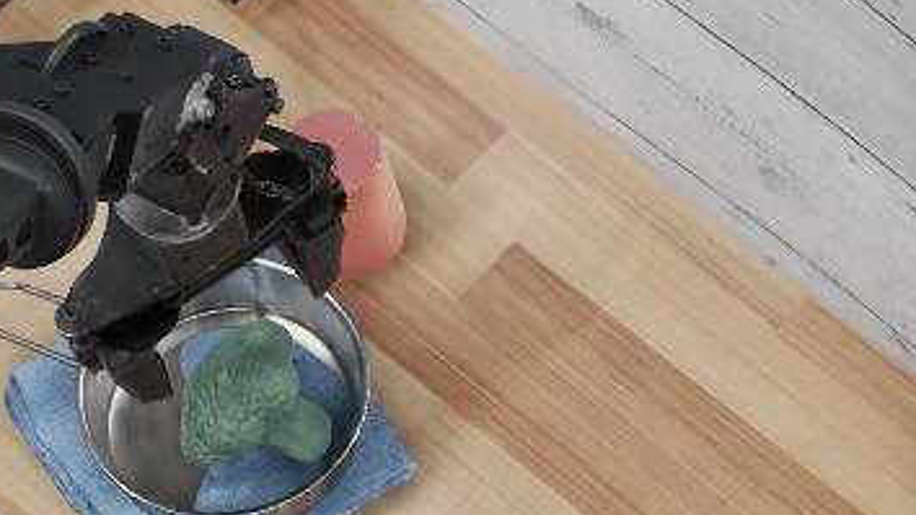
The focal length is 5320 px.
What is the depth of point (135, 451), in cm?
176.1
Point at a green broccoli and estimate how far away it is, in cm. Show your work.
Position in the image: (234, 410)
Endpoints: (253, 321), (256, 447)
Apparent span = √((256 - 253)² + (447 - 321)²) = 126 px
Physical span ≈ 4.1 cm
Distance = focal length × physical span / apparent span = 5320 × 4.1 / 126 = 173.1 cm
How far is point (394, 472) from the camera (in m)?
1.750
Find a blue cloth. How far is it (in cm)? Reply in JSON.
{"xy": [47, 389], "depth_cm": 177.4}
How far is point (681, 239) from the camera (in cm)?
179.6
